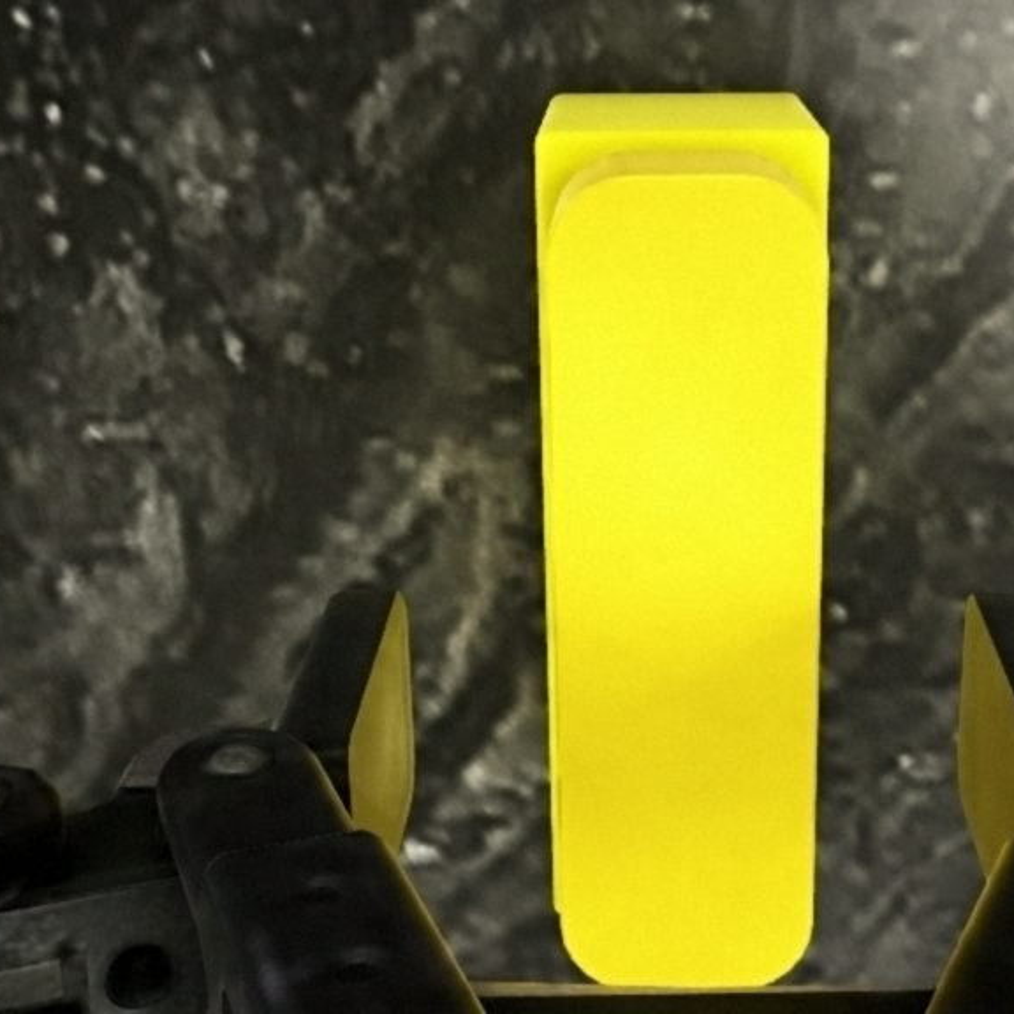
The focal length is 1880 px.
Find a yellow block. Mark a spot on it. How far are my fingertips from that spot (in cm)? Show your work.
Where the fingertips would meet: pixel (684, 664), depth ≈ 19.0 cm
Yellow block: pixel (705, 680), depth ≈ 19.9 cm
Forward = object depth - fingertip depth = 19.9 - 19.0 = 0.9 cm
Right of the fingertips ≈ 0.2 cm
Down from the fingertips ≈ 0.2 cm
Straight-line distance = √(forward² + right² + down²) = √(0.9² + 0.2² + 0.2²) = 0.9 cm
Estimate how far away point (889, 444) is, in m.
0.251
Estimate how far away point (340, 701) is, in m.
0.156
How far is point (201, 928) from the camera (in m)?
0.122
